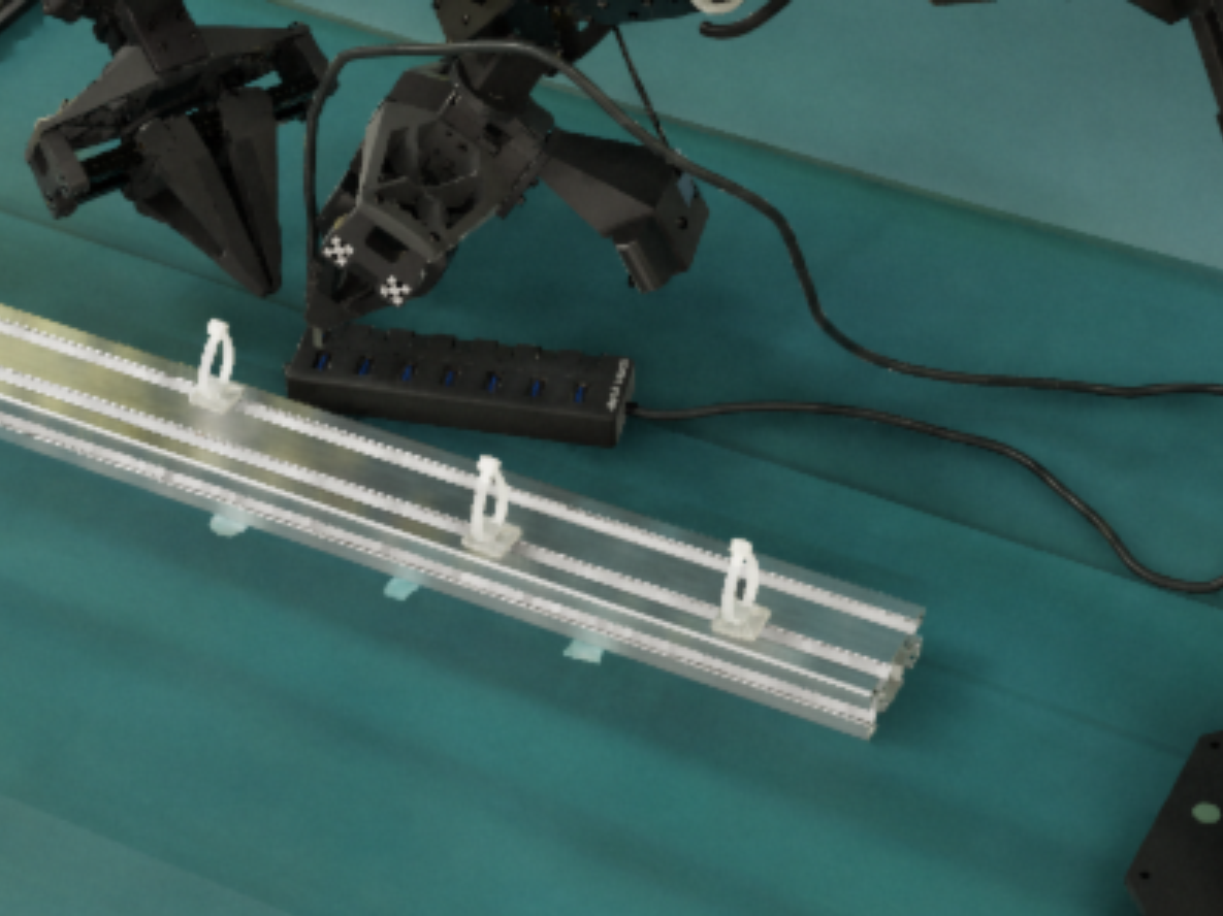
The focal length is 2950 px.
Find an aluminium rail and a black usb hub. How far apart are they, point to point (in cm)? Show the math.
Aluminium rail: pixel (187, 456), depth ≈ 136.0 cm
Black usb hub: pixel (605, 385), depth ≈ 140.1 cm
Difference in the image plane ≈ 19.8 cm
Depth difference = 140.1 − 136.0 = 4.1 cm
Straight-line distance = √(difference in the image plane² + depth difference²) = √(19.8² + 4.1²) = 20.2 cm
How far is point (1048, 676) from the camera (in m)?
1.276
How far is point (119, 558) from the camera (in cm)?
135.5
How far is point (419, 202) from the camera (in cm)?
129.7
